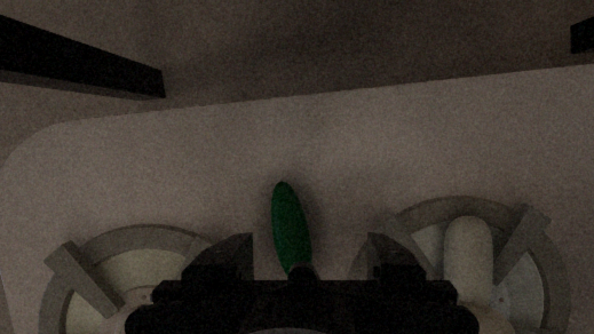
**Hey, is the hand aimed at the green ellipsoid seen at (285, 199) to within about 2 inches?
(1) No (2) Yes**
2

**Hey, is the hand aimed at the surface at (504, 177) to within about 2 inches?
(1) No (2) Yes**
1

**Hey, is the hand aimed at the surface at (150, 269) to within about 2 inches?
(1) No (2) Yes**
1

**What is the depth gap between the gripper fingertips and the green ellipsoid seen at (285, 199), along the approach direction only?
(1) 1.6 inches (2) 3.5 inches (3) 0.7 inches (4) 0.3 inches**
1

**what's the forward distance to the surface at (150, 269) from the fingertips along the gripper's axis
(1) 3.3 inches (2) 2.1 inches**
2

**How far is the surface at (504, 177) from where the picture was taken?
(1) 21.0 inches (2) 14.4 inches (3) 30.5 inches (4) 9.9 inches**
4

